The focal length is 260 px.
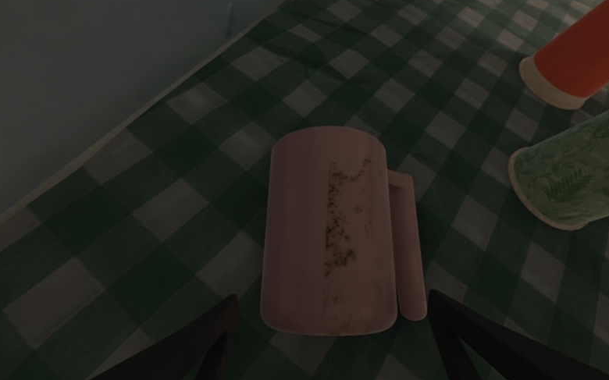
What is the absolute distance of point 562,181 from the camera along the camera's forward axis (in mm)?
190

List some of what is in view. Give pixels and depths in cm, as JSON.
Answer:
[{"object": "pink cup", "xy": [323, 229], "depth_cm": 11.8}]

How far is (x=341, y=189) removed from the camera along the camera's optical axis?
0.407ft

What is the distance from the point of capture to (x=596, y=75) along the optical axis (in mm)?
239

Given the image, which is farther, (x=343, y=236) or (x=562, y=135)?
(x=562, y=135)

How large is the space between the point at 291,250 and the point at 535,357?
0.285ft

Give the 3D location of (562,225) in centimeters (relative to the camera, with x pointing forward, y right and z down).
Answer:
(21.4, 23.2, 3.1)

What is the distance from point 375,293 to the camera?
0.114 meters

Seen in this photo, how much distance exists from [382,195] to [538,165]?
17.9cm

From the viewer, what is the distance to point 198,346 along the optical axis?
0.298ft

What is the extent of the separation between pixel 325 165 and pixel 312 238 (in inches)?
1.45

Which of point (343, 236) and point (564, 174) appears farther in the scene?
point (564, 174)

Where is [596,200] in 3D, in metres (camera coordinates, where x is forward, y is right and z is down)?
(0.180, 0.224, 0.008)

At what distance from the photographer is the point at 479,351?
0.271 ft

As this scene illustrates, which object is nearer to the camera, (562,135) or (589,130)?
(589,130)

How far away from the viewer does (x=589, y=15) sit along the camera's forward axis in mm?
228

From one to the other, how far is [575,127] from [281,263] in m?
0.256

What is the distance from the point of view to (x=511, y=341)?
72 mm
